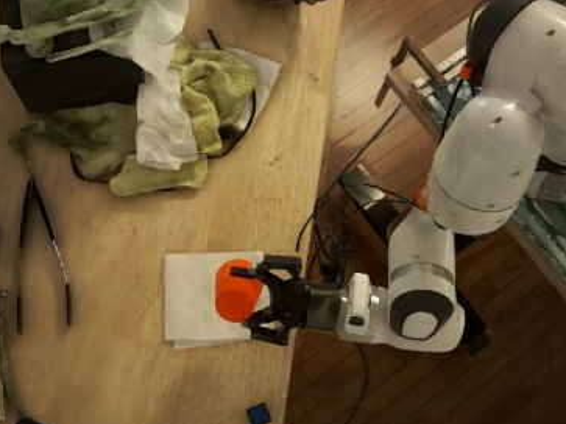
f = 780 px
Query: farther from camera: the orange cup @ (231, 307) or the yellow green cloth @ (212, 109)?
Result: the yellow green cloth
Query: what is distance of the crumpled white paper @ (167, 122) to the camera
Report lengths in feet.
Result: approx. 4.3 feet
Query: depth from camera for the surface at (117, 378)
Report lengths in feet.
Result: approx. 4.1 feet
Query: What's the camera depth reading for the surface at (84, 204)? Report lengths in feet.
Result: approx. 4.4 feet
